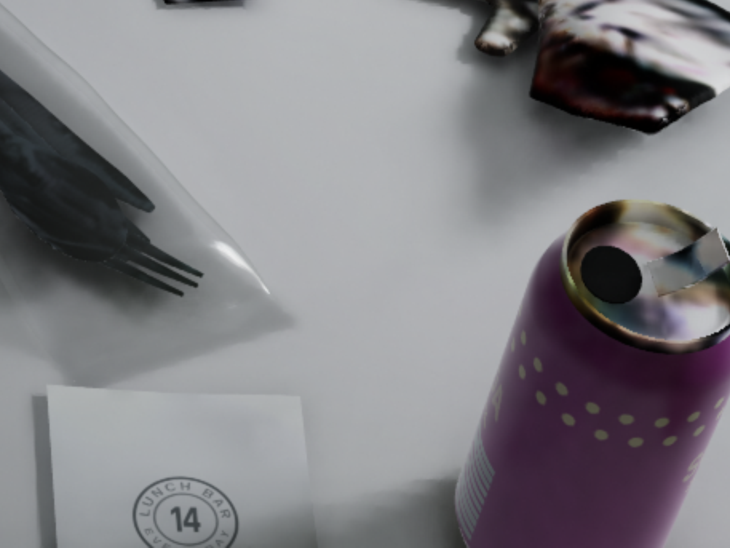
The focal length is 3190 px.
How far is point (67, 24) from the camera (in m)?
1.092
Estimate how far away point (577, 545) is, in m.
0.930
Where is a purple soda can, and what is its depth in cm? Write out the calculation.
Location: (590, 381)
Edges: (503, 352), (715, 427)
Size in pixels = sqrt((715 - 503)^2 + (427 - 352)^2) = 225 px
Physical size: about 6.4 cm
Distance = focal length * physical size / size in pixels = 3190 * 6.4 / 225 = 90.7 cm
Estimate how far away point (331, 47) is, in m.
1.113
